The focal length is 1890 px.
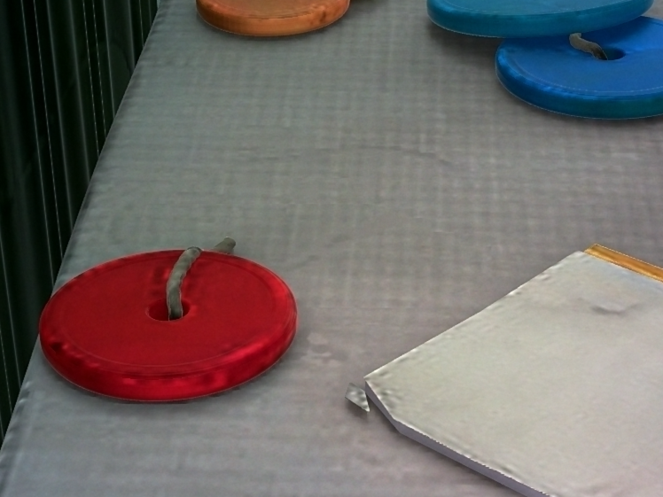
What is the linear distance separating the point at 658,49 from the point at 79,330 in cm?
36.1

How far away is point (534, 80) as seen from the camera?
902 mm

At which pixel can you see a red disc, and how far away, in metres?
[117,334], 0.710 metres

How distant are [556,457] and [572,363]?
6.0cm

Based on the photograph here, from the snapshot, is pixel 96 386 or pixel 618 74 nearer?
pixel 96 386

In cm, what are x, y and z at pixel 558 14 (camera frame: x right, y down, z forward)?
(11.2, -11.6, 93.0)

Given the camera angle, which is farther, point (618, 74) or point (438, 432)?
point (618, 74)

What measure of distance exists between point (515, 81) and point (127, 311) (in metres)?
0.268

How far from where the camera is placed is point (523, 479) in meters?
0.629

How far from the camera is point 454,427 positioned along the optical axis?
658 millimetres

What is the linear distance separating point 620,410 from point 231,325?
150 millimetres

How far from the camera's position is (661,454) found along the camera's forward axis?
2.098 feet

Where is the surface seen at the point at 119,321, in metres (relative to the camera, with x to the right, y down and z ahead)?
(-0.080, 0.028, 0.718)

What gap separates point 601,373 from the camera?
2.246 ft

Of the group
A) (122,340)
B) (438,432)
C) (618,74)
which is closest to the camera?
(438,432)

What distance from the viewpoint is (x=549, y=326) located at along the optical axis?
0.714m

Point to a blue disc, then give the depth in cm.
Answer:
(646,66), 91.2 cm

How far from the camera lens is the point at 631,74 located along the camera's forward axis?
90.4 centimetres

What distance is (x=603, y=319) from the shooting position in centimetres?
71.8
